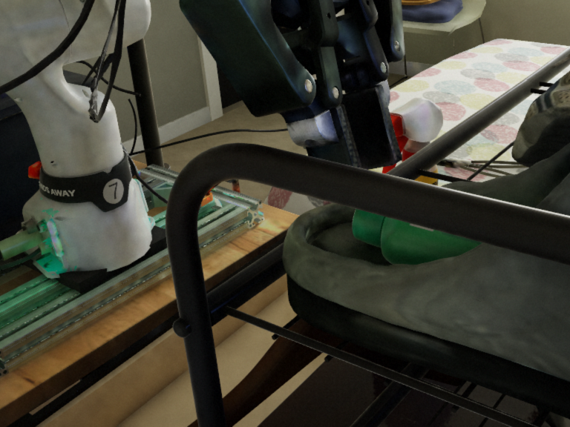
### The surface at 364,185 from the black metal shoe rack at 396,189, distance?
1.2 cm.

### Can you tell how far the black metal shoe rack at 396,189 is from the camera?
[a] 25.0 cm [b] 44.7 cm
[a] 25.0 cm

### So how far away from us is the surface at 16,11 in this picture?
[a] 138.0 cm [b] 90.2 cm
[b] 90.2 cm

### Work out how far the surface at 543,285 is from the camera's viewpoint.
[a] 27.5 cm [b] 12.7 cm [c] 2.7 cm [d] 5.8 cm
[a] 27.5 cm

### Distance from camera to the surface at 3,30: does it exceed 41 cm?
[a] Yes [b] No
[a] Yes

